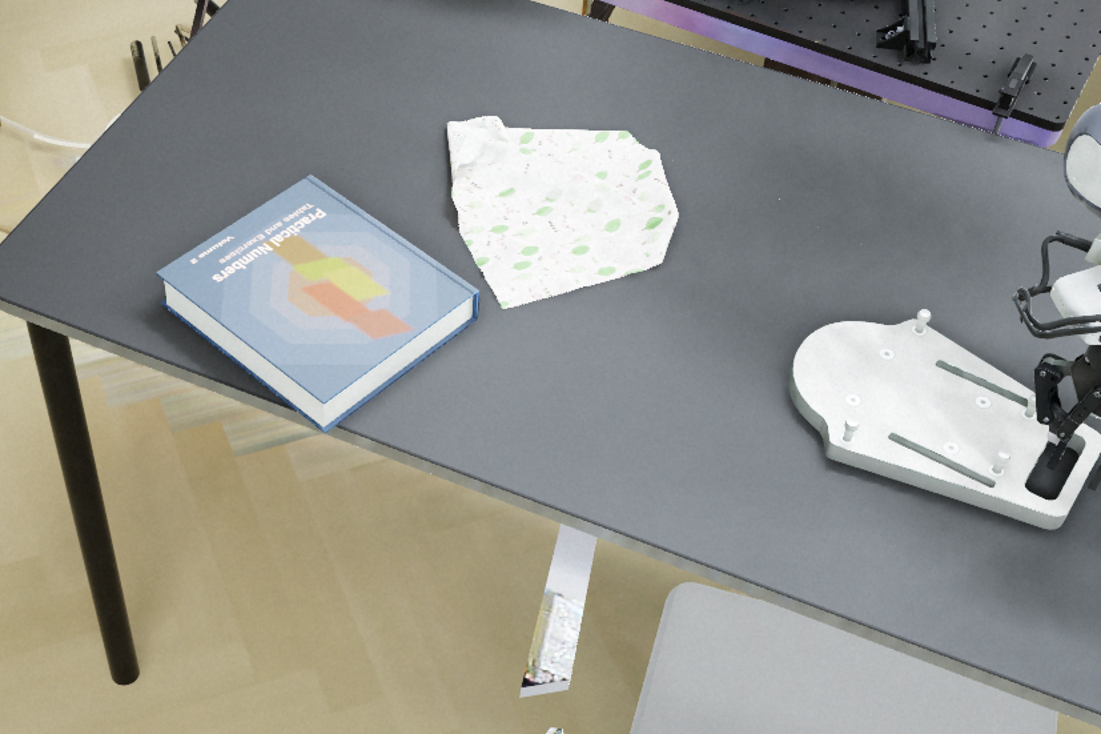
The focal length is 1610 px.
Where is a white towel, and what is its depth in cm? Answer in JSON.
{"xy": [519, 193], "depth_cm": 169.2}
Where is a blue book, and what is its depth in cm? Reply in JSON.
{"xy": [286, 279], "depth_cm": 154.7}
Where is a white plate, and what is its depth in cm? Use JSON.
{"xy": [895, 400], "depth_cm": 148.6}
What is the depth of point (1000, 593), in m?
1.376
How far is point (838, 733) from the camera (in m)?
1.628
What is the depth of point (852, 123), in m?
1.778
